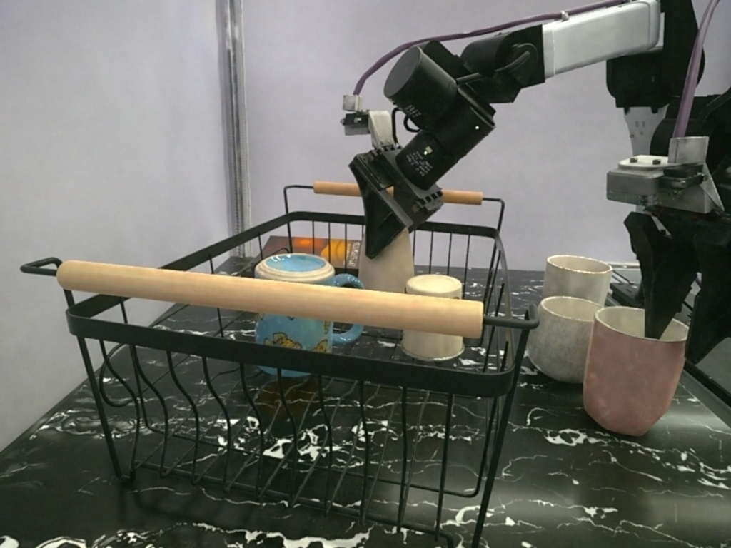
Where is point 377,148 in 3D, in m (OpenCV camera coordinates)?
(0.015, -0.149, 0.541)

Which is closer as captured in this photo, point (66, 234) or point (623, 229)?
point (66, 234)

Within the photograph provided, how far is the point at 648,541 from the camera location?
0.340 meters

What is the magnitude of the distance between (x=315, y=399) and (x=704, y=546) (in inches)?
13.80

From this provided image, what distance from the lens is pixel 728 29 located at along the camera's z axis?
92.3 cm

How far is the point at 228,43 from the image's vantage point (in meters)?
0.936

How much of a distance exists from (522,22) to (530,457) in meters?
0.460

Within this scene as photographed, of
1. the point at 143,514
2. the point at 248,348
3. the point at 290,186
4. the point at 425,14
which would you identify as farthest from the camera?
the point at 425,14

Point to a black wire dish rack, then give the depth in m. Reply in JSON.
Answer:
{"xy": [109, 284], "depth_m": 0.266}

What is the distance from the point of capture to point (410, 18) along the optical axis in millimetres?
943

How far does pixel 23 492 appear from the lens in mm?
361

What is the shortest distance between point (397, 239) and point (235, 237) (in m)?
0.196

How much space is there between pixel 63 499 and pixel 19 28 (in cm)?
42.3

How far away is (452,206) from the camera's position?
1061 mm

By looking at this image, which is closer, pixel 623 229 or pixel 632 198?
pixel 632 198

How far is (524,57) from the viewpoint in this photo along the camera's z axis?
45.7 cm

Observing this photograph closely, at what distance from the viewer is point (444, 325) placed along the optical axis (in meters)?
0.224

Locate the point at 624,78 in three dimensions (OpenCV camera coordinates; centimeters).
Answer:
(34.4, -25.9, 60.6)
